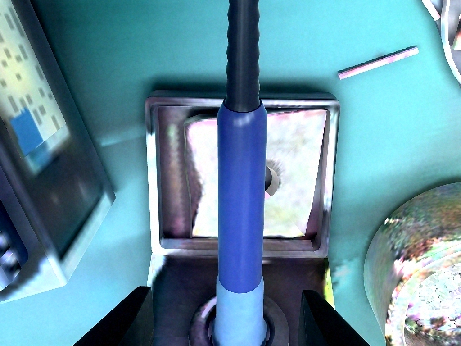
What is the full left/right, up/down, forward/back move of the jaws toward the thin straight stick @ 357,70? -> 0.057 metres right; 0.015 metres up; 0.140 metres forward
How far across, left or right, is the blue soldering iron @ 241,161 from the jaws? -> 0.004 metres right
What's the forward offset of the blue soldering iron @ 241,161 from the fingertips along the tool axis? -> about 0.046 metres
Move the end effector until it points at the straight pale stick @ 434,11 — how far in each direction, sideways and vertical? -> 0.087 metres right; 0.041 metres up
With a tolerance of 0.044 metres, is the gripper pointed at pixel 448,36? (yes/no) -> no
